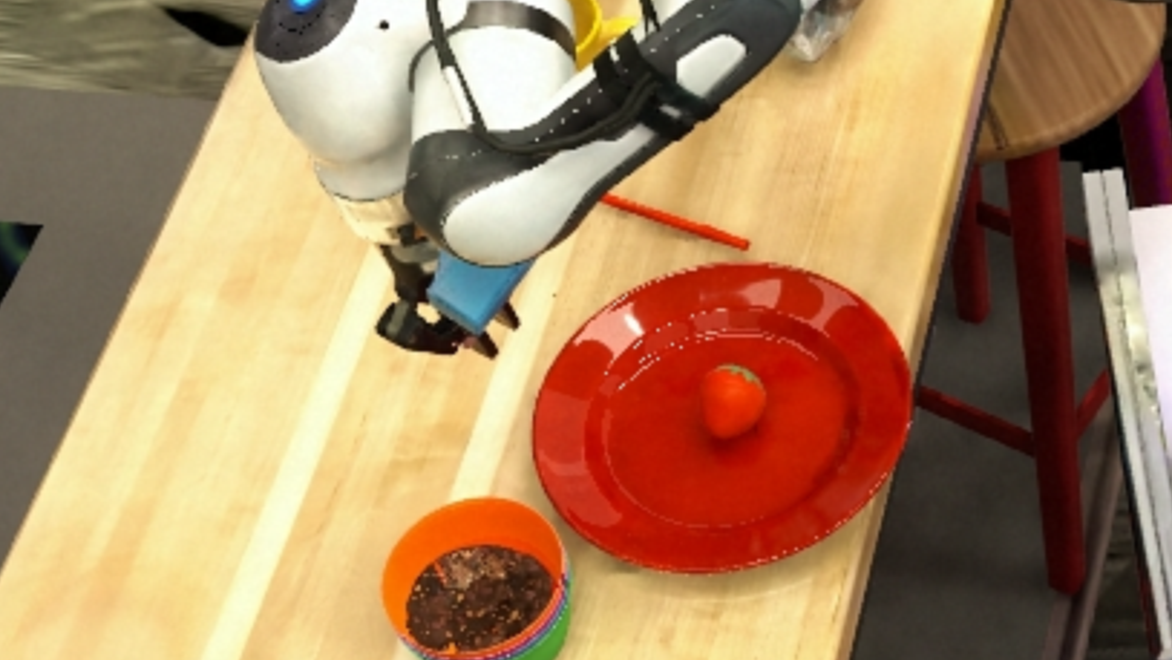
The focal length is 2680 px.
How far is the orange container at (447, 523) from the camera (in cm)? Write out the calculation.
Actual span ≈ 11.7 cm
Opposite edges: (409, 642), (538, 513)
Span in the image = sqrt((538 - 409)^2 + (642 - 513)^2) = 182 px
Distance from the camera = focal length * actual span / span in the image = 2680 * 11.7 / 182 = 172.3 cm
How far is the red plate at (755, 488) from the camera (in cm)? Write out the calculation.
Actual span ≈ 25.6 cm
Opposite edges: (533, 417), (909, 417)
Span in the image = 909 - 533 = 376 px
Distance from the camera = focal length * actual span / span in the image = 2680 * 25.6 / 376 = 182.5 cm
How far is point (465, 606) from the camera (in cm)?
171.2
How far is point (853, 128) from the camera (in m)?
1.972
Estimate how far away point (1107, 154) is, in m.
2.878
